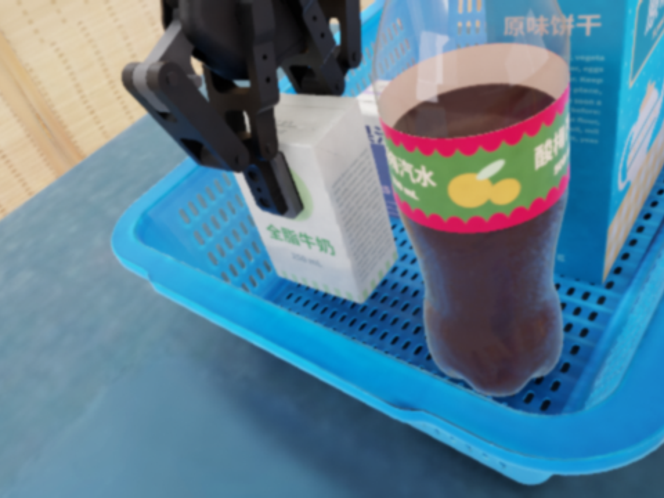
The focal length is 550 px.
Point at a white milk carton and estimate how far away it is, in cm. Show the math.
Position in the image: (358, 227)
Edges: (284, 92), (338, 297)
Apparent size = √((338 - 284)² + (297 - 92)²) = 212 px
Physical size ≈ 11.6 cm
Depth = focal length · physical size / apparent size = 550 · 11.6 / 212 = 30.1 cm
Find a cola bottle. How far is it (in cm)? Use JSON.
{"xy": [464, 98], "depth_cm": 16.2}
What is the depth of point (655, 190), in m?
0.333
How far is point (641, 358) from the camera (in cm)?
15.8
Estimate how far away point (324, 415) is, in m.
0.300
